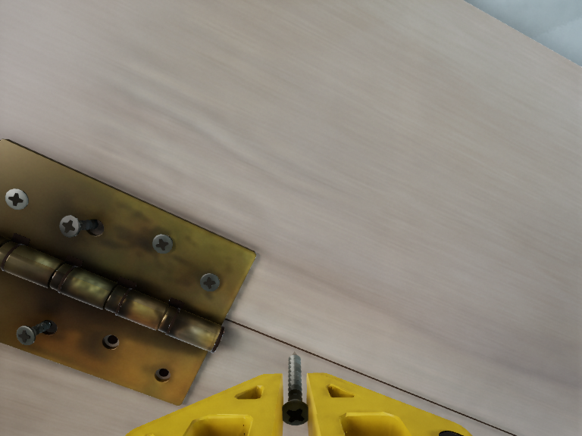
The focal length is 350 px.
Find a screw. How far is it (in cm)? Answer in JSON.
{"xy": [293, 412], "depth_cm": 8.5}
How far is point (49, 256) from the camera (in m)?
0.129
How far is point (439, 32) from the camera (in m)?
0.130
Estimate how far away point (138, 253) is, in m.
0.135
